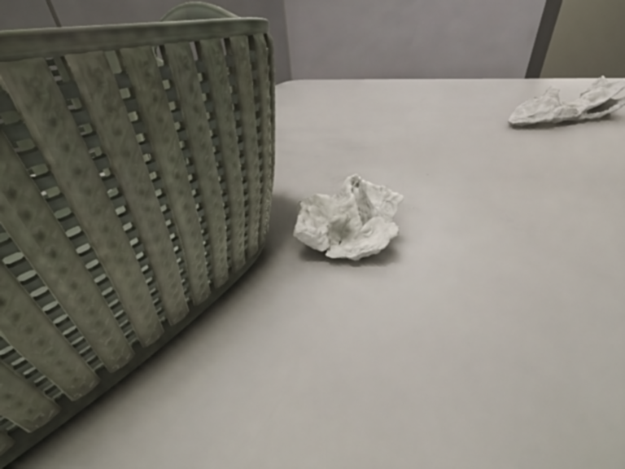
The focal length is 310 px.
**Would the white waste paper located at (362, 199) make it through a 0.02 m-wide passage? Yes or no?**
No.

